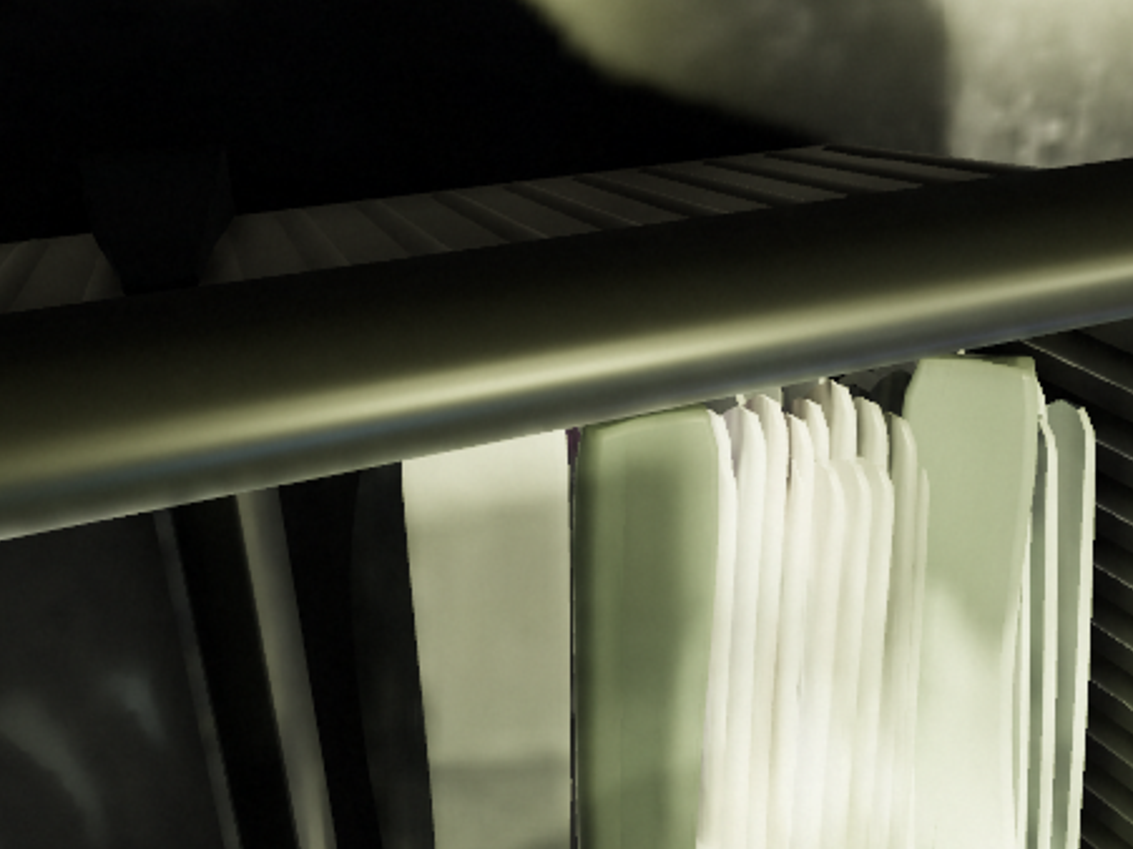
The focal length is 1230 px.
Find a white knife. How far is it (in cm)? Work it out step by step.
Position in the image: (498, 619)
Endpoints: (427, 771), (569, 767)
Size in the image = sqrt((569 - 427)**2 + (771 - 767)**2) = 142 px
True size ~ 1.1 cm
Depth = focal length * true size / size in the image = 1230 * 1.1 / 142 = 9.5 cm
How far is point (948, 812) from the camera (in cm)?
12.7
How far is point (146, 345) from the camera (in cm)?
4.8
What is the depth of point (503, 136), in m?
0.124
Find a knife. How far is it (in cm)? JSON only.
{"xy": [978, 423], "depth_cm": 11.1}
